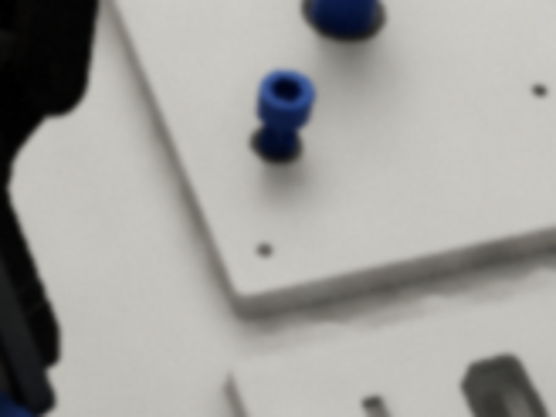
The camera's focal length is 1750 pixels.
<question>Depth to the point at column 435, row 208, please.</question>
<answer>40.8 cm</answer>
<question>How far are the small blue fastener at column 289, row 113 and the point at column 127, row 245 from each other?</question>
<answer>4.8 cm</answer>
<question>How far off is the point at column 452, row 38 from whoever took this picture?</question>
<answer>44.3 cm</answer>
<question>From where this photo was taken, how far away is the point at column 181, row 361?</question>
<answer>38.3 cm</answer>
